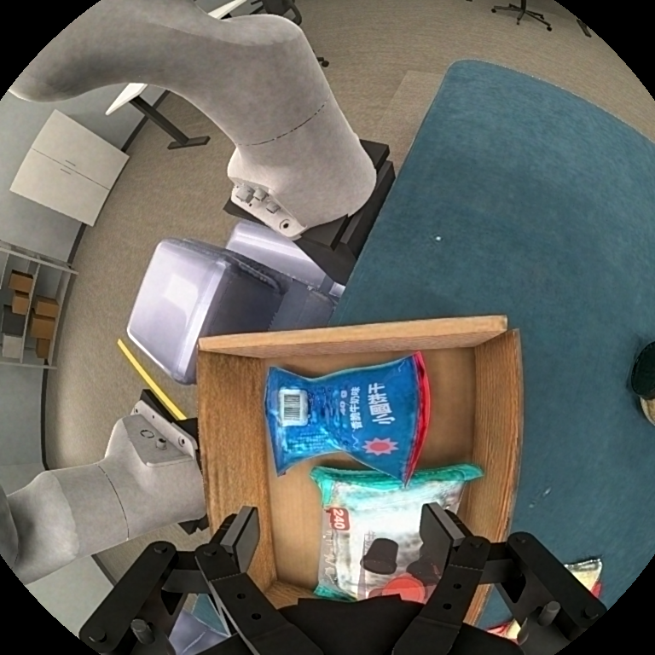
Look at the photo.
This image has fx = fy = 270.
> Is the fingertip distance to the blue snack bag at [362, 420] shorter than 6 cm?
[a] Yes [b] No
[b] No
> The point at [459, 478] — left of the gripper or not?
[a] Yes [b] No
[b] No
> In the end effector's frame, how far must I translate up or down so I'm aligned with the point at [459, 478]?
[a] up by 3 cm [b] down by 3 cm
[b] down by 3 cm
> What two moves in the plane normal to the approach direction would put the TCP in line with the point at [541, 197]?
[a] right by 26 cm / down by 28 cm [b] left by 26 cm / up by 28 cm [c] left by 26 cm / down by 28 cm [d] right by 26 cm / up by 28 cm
[d] right by 26 cm / up by 28 cm
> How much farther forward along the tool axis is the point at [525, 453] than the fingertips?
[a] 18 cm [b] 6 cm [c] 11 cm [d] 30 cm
[c] 11 cm
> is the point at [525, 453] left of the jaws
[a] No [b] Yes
[a] No
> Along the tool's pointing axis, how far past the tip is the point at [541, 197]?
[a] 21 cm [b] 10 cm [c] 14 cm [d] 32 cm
[b] 10 cm
